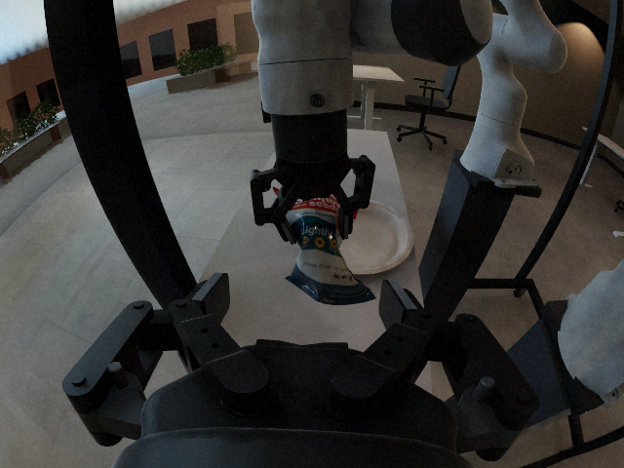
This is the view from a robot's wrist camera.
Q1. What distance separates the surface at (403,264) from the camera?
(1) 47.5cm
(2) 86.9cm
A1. (1) 47.5cm

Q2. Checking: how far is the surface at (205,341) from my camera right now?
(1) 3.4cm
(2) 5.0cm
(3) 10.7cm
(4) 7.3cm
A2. (4) 7.3cm

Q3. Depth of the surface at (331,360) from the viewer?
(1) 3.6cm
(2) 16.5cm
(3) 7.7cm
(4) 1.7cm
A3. (3) 7.7cm

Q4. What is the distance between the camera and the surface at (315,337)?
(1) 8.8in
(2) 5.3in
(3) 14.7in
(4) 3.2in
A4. (3) 14.7in

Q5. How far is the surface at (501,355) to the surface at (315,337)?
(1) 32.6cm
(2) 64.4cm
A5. (1) 32.6cm

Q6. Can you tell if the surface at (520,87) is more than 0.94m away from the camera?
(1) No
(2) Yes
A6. (1) No

